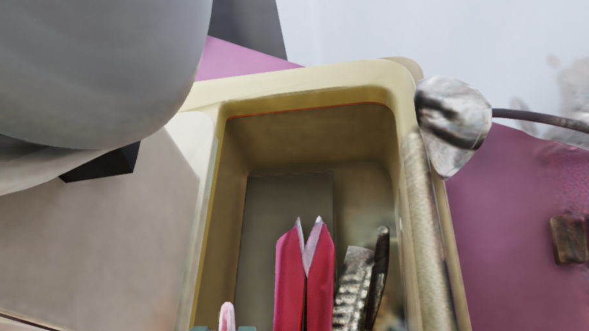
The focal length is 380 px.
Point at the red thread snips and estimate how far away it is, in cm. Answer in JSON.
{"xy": [284, 320], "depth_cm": 18.6}
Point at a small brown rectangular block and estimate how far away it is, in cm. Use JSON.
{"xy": [571, 248], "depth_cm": 20.5}
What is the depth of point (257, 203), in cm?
23.4
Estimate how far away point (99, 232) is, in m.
0.11
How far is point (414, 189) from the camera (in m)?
0.16
